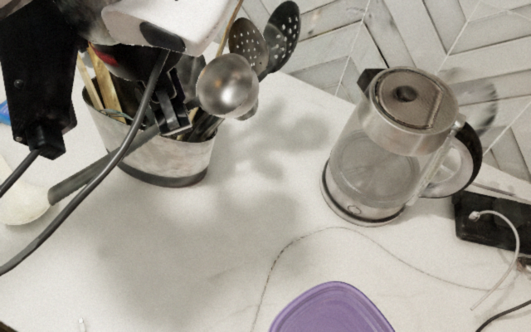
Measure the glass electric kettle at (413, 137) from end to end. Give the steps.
True size ≈ 23.7 cm
Edge pixels: (383, 218), (436, 76)
Size in the image = √((436 - 383)² + (218 - 76)²) = 152 px
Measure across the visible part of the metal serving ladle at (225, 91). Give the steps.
True size ≈ 6.9 cm
Edge pixels: (214, 115), (243, 57)
Size in the image = √((243 - 214)² + (115 - 57)²) = 65 px
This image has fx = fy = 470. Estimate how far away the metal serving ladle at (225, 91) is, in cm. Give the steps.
Distance from the camera = focal length · true size / size in the image = 470 · 6.9 / 65 = 49.9 cm
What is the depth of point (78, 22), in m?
0.32
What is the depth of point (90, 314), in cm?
65.5
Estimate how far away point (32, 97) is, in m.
0.32
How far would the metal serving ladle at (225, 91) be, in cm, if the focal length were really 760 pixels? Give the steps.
Distance from the camera = focal length · true size / size in the image = 760 · 6.9 / 65 = 80.7 cm
